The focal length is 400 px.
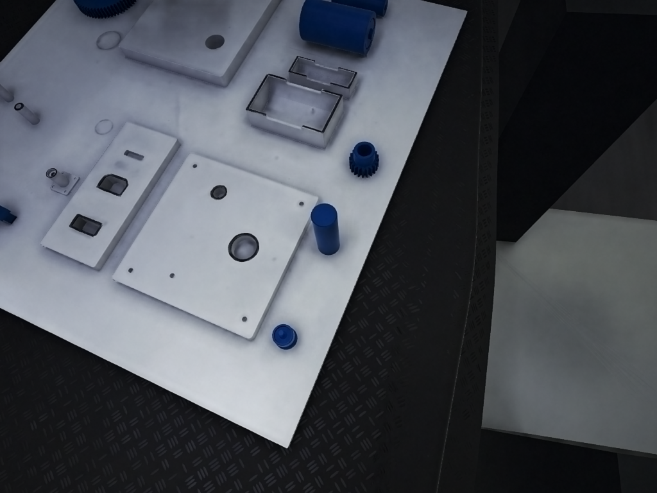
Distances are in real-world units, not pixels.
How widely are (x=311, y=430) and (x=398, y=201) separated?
16.9 centimetres

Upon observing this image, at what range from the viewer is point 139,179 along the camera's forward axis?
1.008ft

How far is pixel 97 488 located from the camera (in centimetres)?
24.5

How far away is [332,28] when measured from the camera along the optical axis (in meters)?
0.329

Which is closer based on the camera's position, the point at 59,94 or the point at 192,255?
the point at 192,255

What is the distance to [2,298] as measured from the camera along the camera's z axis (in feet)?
0.944

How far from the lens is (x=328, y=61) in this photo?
0.350 metres

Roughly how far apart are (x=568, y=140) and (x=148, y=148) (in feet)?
1.645

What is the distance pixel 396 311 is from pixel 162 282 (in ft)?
0.527

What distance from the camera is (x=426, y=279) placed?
0.281 metres

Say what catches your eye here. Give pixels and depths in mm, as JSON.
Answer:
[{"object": "large blue cylinder", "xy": [340, 18], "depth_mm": 325}, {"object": "blue peg", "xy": [322, 222], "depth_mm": 240}]

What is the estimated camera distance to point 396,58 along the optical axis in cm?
34.7

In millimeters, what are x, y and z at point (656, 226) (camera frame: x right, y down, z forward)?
(670, -40, 825)

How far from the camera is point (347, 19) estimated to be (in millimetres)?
324

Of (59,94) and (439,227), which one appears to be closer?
(439,227)

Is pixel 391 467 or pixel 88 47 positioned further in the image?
pixel 88 47

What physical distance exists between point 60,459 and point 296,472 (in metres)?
0.149

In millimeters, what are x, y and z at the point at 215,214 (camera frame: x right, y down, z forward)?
(-82, -23, 292)
